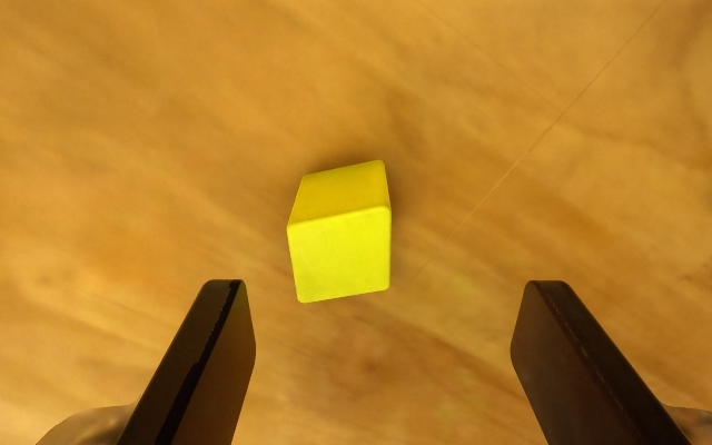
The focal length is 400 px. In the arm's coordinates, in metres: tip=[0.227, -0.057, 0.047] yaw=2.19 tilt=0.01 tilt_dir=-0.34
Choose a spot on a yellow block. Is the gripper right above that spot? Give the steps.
Yellow block: pixel (358, 224)
Spot straight below the gripper: (378, 235)
Offset right in the picture ≈ -0.005 m
Offset up in the picture ≈ 0.003 m
Picture right, in the arm's axes = (cos(yaw), sin(yaw)) = (cos(2.19), sin(2.19)) = (-0.580, 0.814)
Picture up, in the arm's axes = (-sin(yaw), cos(yaw)) = (-0.814, -0.580)
Move = offset right * picture right + offset up * picture up = -0.005 * (-0.580, 0.814) + 0.003 * (-0.814, -0.580) = (0.000, -0.006) m
New position = tip + move = (0.227, -0.057) + (0.000, -0.006) = (0.227, -0.063) m
Distance to move = sqrt(0.000^2 + (-0.006)^2) = 0.006 m
Lined up (within 0.02 m)? 0.006 < 0.02, so yes
